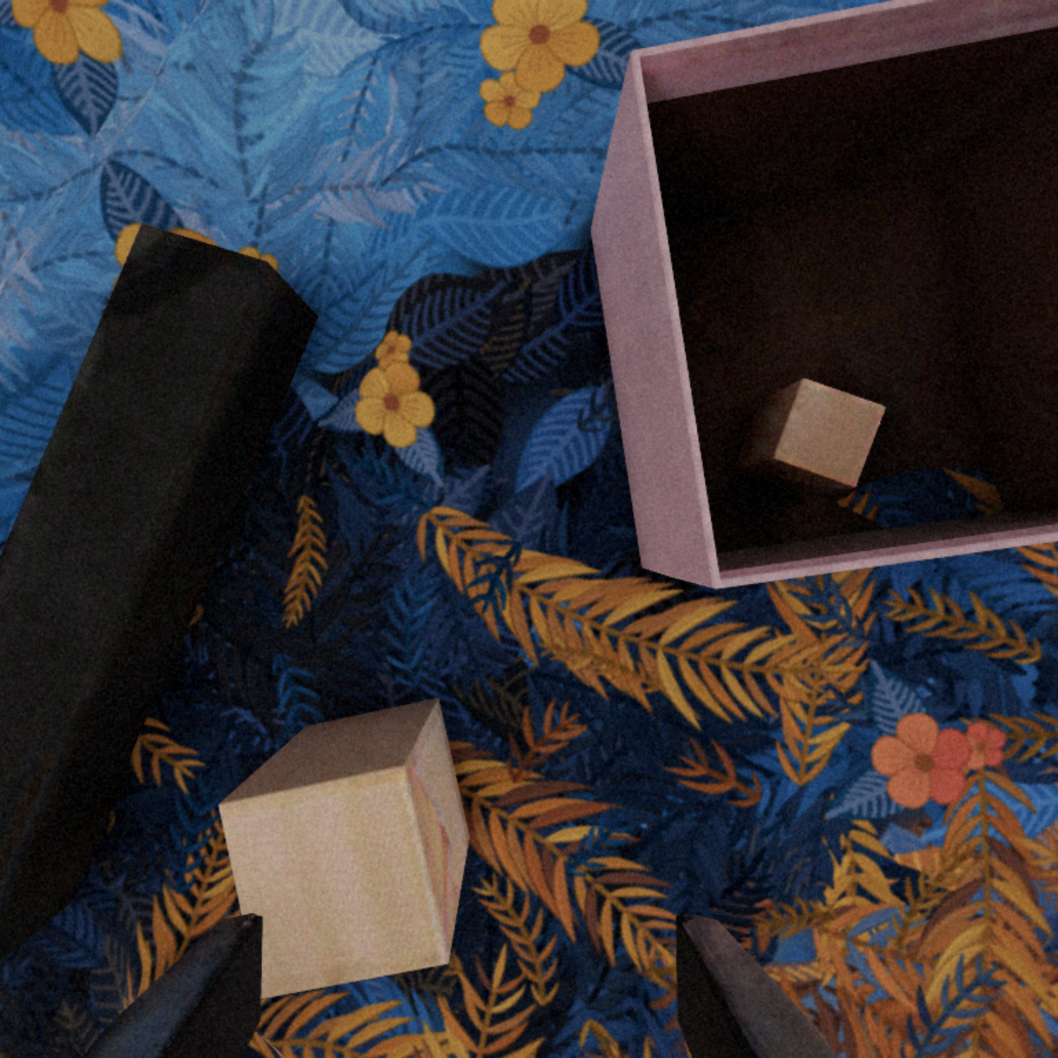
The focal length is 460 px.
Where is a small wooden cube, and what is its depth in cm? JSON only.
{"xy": [785, 444], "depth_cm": 15.9}
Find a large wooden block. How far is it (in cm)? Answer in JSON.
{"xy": [360, 886], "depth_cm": 13.9}
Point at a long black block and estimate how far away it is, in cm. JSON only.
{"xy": [186, 452], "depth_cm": 16.0}
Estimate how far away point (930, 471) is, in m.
0.18
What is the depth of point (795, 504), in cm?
18.8
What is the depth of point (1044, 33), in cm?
13.3
